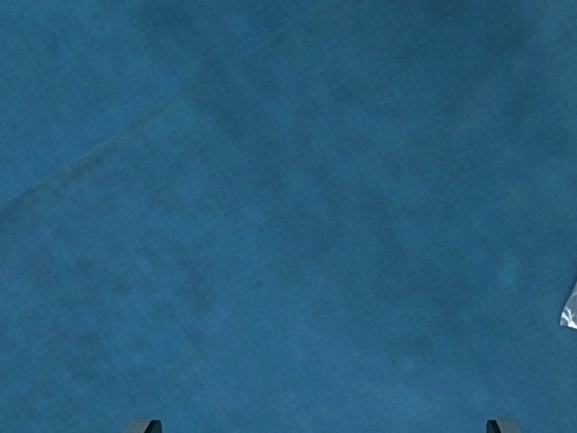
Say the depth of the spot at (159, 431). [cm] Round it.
19
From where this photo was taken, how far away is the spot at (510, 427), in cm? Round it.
18
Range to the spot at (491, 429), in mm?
179
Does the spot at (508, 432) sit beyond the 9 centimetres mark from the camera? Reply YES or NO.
YES.
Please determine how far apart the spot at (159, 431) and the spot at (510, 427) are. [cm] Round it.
9
